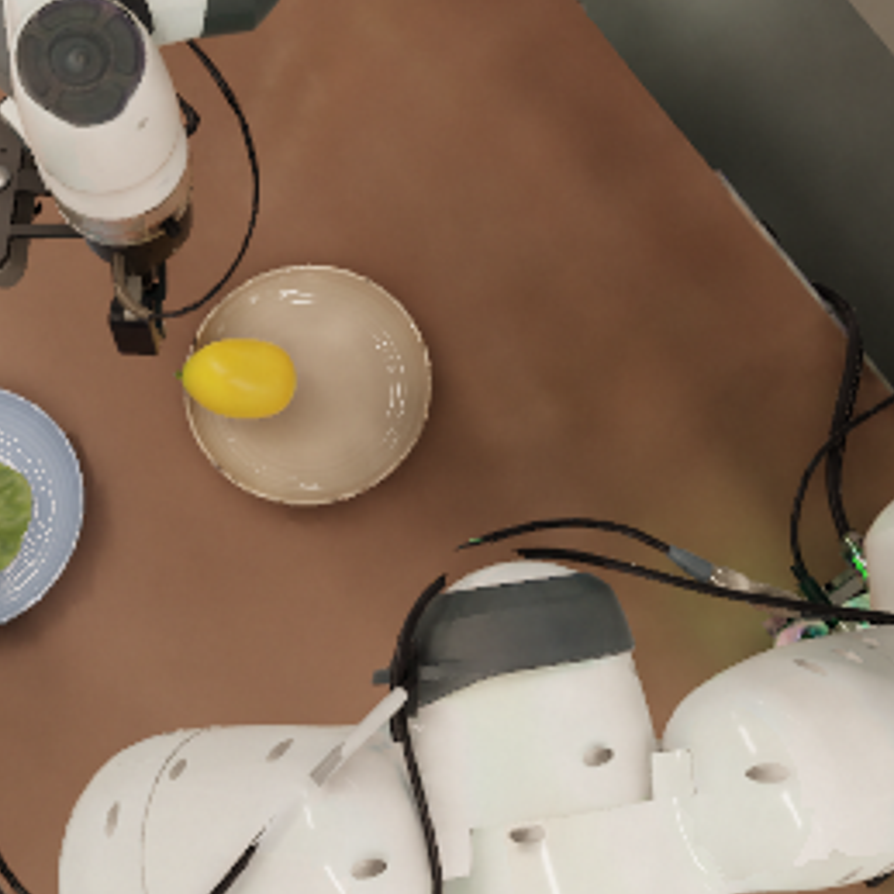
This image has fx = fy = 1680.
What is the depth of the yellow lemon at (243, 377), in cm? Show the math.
True size: about 9.6 cm
Edge pixels: (176, 377), (296, 377)
Size in the image = 296 - 176 = 120 px
Distance = focal length * true size / size in the image = 1680 * 9.6 / 120 = 134.4 cm
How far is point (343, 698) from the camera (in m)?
1.296
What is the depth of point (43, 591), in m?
1.302
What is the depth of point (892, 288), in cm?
218.8
